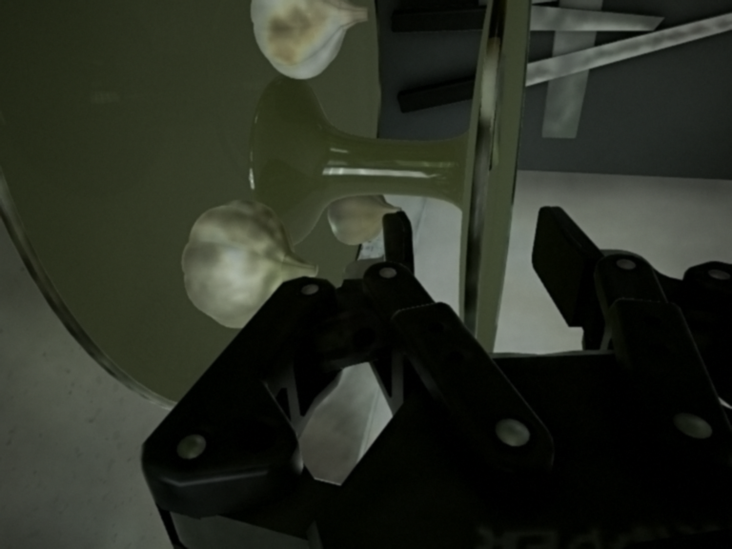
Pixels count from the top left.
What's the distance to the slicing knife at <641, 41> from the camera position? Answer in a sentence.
The range from the camera to the slicing knife at <641, 41> is 48.7 cm.
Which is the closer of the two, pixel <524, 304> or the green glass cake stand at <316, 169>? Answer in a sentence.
Between pixel <524, 304> and the green glass cake stand at <316, 169>, the one closer to the camera is the green glass cake stand at <316, 169>.
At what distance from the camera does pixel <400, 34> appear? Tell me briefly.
The image puts pixel <400, 34> at a depth of 55.7 cm.
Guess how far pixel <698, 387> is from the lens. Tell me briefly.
The image puts pixel <698, 387> at a depth of 8.0 cm.
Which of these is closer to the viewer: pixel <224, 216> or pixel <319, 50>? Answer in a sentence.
Looking at pixel <224, 216> and pixel <319, 50>, the camera sits closer to pixel <224, 216>.
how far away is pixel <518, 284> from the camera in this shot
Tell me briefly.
Pixel <518, 284> is at a depth of 59.1 cm.
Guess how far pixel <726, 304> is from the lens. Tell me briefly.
The camera depth at pixel <726, 304> is 11.2 cm.
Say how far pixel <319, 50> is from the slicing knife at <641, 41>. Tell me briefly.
Pixel <319, 50> and the slicing knife at <641, 41> are 40.6 cm apart.
